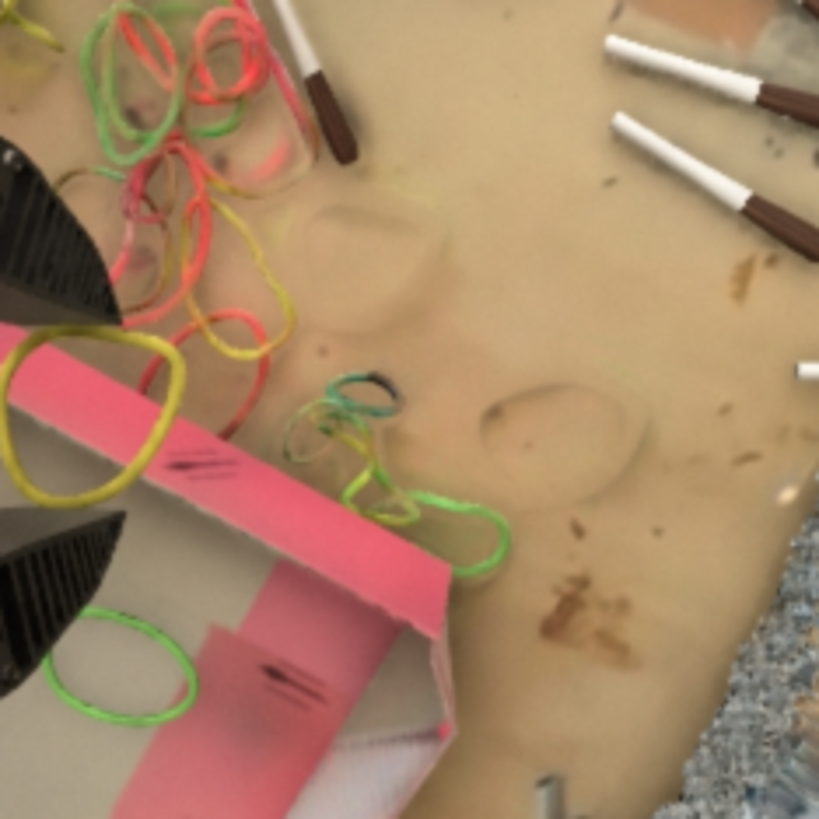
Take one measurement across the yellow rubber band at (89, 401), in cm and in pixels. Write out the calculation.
Actual size ≈ 3.8 cm
Endpoints: (89, 326), (89, 507)
Size in pixels = 507 - 326 = 181 px
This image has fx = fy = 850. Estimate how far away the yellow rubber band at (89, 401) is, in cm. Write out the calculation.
Distance from the camera = focal length · actual size / size in pixels = 850 · 3.8 / 181 = 17.8 cm
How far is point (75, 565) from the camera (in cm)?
15.8
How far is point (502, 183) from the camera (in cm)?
23.4
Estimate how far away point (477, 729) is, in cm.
26.1
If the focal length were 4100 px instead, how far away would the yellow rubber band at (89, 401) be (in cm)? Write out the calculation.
Distance from the camera = focal length · actual size / size in pixels = 4100 · 3.8 / 181 = 86.1 cm
